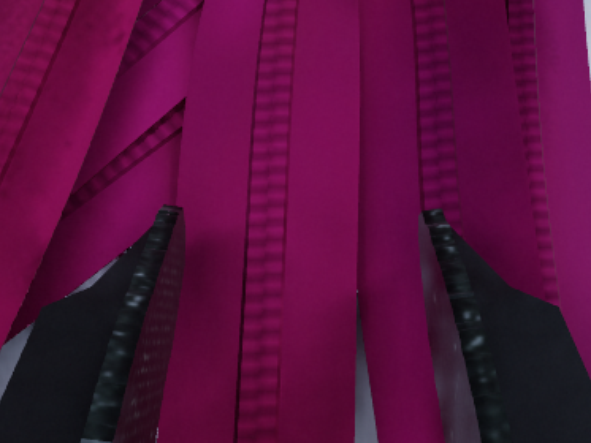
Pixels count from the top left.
[request] Can you see whether the point at (x=572, y=421) or the point at (x=127, y=231) is farther from the camera?
[reply] point at (x=127, y=231)
[request] Tell me the distance between the point at (x=214, y=73) and the point at (x=170, y=163). I need it in millimeters. Leave out the unit.
[reply] 19
[request] For the log: distance between the point at (x=409, y=396) and the point at (x=509, y=220)? I need it in millimeters. Leave out the unit.
[reply] 36
[request] Tell me the distance between the point at (x=127, y=231) and the point at (x=173, y=189). I need it in millimeters. Leave out the unit.
[reply] 11
[request] the depth at the point at (x=170, y=163)? I need it in millimeters. Leave out the unit.
[reply] 154
[request] Can you tell how far the point at (x=509, y=220) is from the camera? I need it in millimeters. Leave out the unit.
[reply] 150
[request] So how far away from us is the point at (x=409, y=396) in this picture? I need it in millimeters. Leave out the unit.
[reply] 144
[request] Depth to the point at (x=214, y=73), please. I need it in millimeters. Leave out the unit.
[reply] 154
